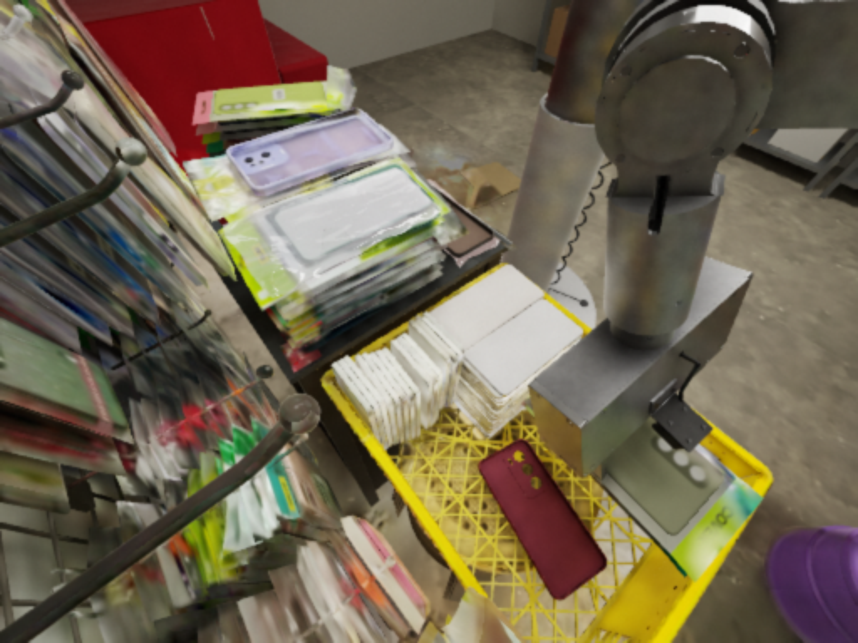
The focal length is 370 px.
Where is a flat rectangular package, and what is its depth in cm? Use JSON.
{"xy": [394, 206], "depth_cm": 39.9}
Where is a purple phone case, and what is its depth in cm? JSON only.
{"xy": [315, 158], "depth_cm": 42.1}
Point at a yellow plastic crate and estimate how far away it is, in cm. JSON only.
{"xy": [664, 608], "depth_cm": 32.9}
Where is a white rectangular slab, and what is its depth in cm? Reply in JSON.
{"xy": [506, 302], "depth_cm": 50.9}
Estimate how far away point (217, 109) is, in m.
0.521
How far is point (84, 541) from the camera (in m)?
0.321
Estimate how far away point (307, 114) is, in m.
0.549
